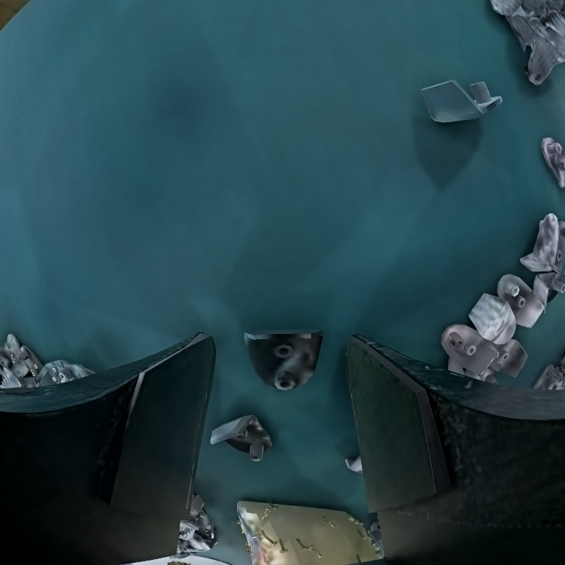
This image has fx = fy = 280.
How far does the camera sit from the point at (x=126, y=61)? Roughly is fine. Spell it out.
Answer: Eight centimetres.
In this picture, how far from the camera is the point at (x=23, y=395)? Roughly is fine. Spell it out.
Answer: Three centimetres.
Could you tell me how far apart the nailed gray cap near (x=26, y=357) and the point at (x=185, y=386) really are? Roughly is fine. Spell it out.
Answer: Thirteen centimetres.
